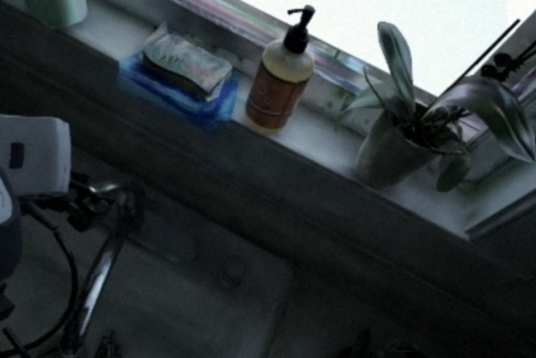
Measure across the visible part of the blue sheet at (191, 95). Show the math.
Physical size ≈ 16.9 cm
Opposite edges: (116, 80), (234, 104)
Apparent size = √((234 − 116)² + (104 − 80)²) = 120 px
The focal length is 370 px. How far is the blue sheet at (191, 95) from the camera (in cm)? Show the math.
Depth = focal length × physical size ÷ apparent size = 370 × 16.9 ÷ 120 = 52.1 cm
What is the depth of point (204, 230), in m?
0.691
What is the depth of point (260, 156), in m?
0.574
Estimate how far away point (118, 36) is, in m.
0.566
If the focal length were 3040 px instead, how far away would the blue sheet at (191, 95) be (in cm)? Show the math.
Depth = focal length × physical size ÷ apparent size = 3040 × 16.9 ÷ 120 = 428.1 cm
